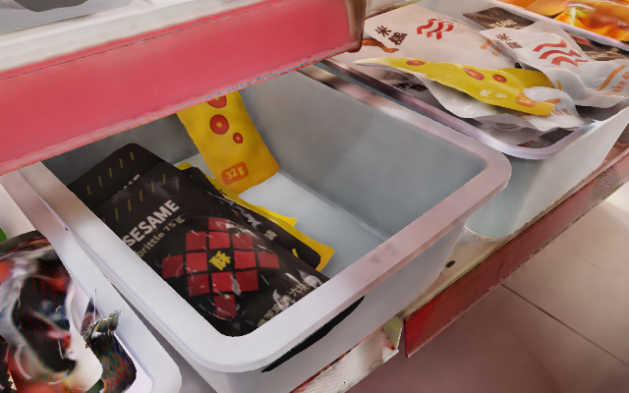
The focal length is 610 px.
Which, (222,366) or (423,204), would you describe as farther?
(423,204)

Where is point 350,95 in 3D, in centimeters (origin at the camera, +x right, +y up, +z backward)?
(3.1, 8.7, -52.5)

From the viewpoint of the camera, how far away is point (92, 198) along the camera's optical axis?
1.483 feet

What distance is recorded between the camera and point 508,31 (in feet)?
1.953

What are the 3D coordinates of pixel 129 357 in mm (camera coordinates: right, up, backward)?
(-91, -79, -298)

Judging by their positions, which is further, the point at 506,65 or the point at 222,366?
the point at 506,65

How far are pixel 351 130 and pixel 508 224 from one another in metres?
0.160

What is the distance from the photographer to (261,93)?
608mm

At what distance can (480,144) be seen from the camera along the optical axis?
46.3 cm

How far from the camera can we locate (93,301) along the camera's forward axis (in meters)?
0.328

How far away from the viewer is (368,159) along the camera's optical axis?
531 mm

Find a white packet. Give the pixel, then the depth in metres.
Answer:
[580,84], 0.513 metres

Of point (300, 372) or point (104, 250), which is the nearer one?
point (104, 250)

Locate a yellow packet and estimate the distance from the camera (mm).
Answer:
[514, 84], 509 mm

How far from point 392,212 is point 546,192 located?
0.463ft

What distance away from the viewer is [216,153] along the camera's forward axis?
58.2cm

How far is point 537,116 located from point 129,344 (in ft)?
1.128

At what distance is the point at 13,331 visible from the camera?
0.304 metres

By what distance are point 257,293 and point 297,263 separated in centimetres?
3.7
